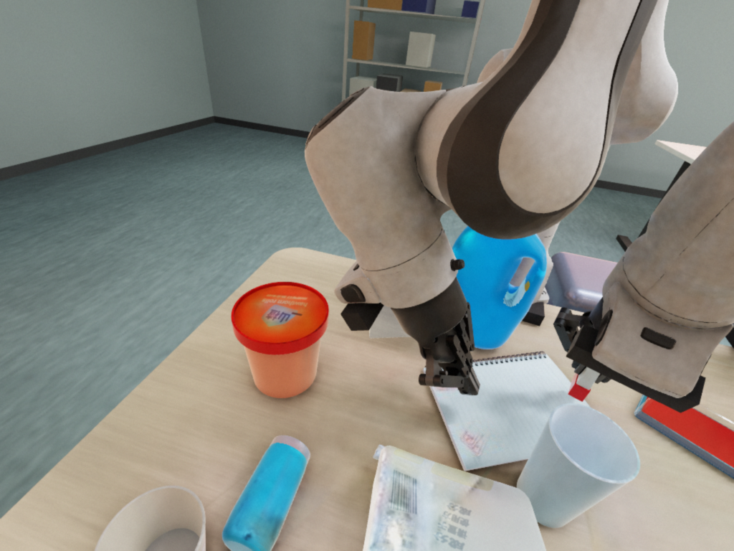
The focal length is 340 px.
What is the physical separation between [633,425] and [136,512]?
1.906ft

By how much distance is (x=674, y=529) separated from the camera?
36.2cm

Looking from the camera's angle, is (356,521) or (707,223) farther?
(356,521)

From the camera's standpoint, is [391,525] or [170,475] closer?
[391,525]

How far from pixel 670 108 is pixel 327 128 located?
1.529 ft

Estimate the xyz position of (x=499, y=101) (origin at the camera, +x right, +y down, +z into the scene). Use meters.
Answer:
(0.071, -0.094, 0.185)

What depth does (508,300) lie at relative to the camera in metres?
0.493

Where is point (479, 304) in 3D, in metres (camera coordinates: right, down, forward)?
(0.165, 0.043, 0.503)

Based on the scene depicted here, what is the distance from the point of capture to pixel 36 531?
1.026 ft

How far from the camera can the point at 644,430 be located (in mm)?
457

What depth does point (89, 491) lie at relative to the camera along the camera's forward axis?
13.49 inches

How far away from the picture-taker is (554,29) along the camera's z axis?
0.580 ft

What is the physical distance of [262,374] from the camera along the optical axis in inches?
16.50

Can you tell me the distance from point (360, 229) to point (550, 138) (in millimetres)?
150

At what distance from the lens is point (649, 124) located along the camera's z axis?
447mm

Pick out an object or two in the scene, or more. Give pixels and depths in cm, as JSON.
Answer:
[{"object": "blue cylinder", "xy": [278, 488], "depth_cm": 31.9}, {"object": "red capped stamp", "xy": [579, 388], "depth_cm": 44.0}, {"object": "light blue cup", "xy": [593, 465], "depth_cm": 34.5}]

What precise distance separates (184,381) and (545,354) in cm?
52.9

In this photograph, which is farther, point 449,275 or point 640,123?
point 640,123
